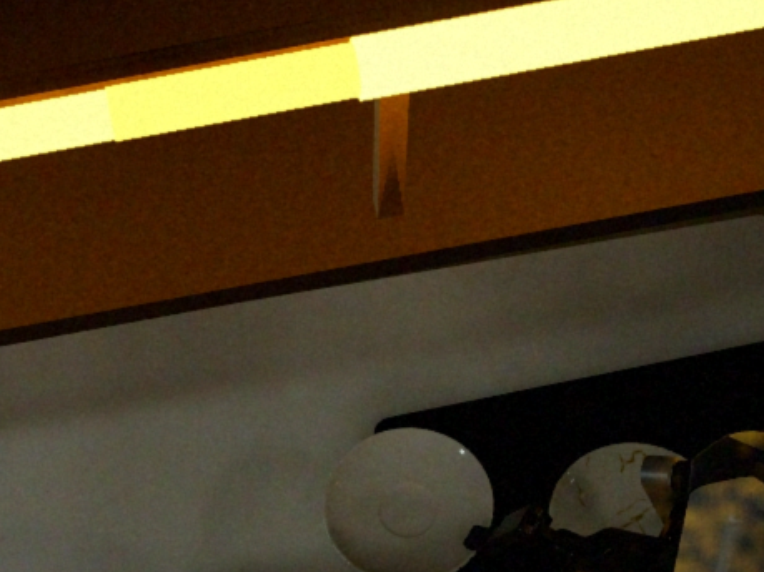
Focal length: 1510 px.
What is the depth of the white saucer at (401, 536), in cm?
129.1
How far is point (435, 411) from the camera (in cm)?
140.8
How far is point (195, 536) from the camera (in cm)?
138.7
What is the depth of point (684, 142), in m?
0.88
